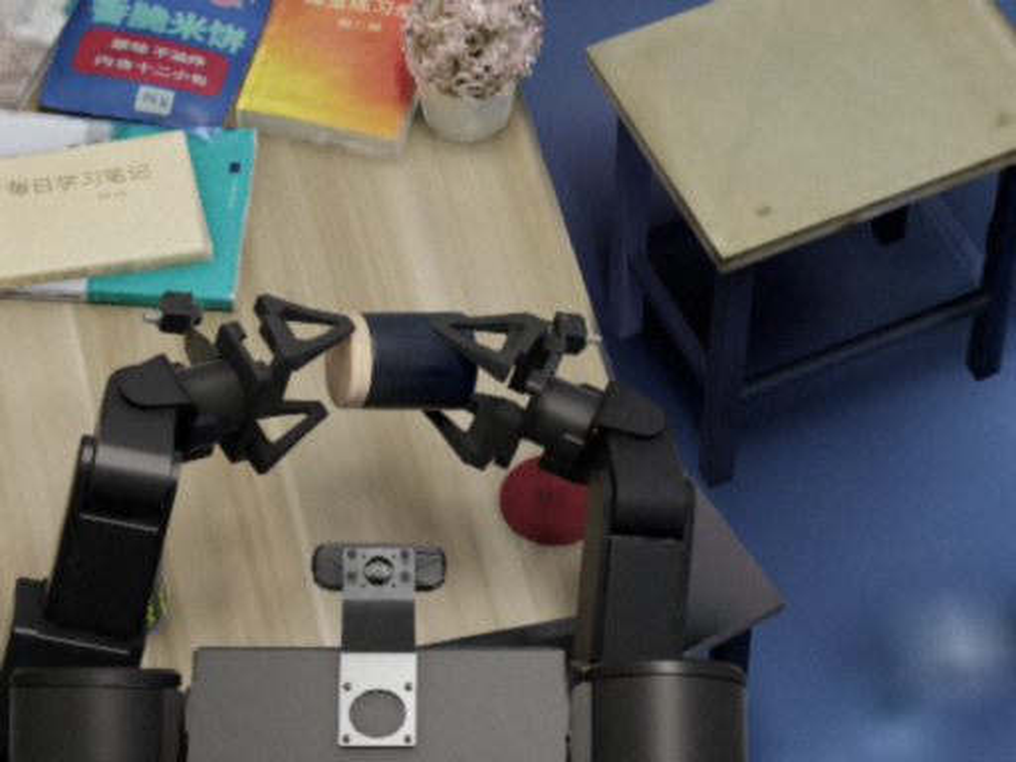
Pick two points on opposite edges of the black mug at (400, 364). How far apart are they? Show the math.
Real span ≈ 7.8 cm
Opposite edges: (400, 312), (400, 410)
Span in pixels = 410 - 312 = 98 px
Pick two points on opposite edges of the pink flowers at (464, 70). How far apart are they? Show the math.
Real span ≈ 11.3 cm
Opposite edges: (411, 70), (531, 70)
Span in pixels = 531 - 411 = 120 px
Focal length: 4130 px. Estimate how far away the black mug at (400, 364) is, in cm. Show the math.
Depth = focal length * real span / span in pixels = 4130 * 7.8 / 98 = 328.7 cm
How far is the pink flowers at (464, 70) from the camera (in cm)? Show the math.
Depth = focal length * real span / span in pixels = 4130 * 11.3 / 120 = 388.9 cm
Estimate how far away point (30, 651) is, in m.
3.164
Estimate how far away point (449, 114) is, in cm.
369.0
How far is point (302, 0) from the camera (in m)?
3.790
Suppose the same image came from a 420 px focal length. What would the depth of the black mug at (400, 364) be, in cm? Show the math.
Depth = focal length * real span / span in pixels = 420 * 7.8 / 98 = 33.4 cm
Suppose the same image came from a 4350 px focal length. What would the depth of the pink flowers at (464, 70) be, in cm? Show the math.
Depth = focal length * real span / span in pixels = 4350 * 11.3 / 120 = 409.6 cm
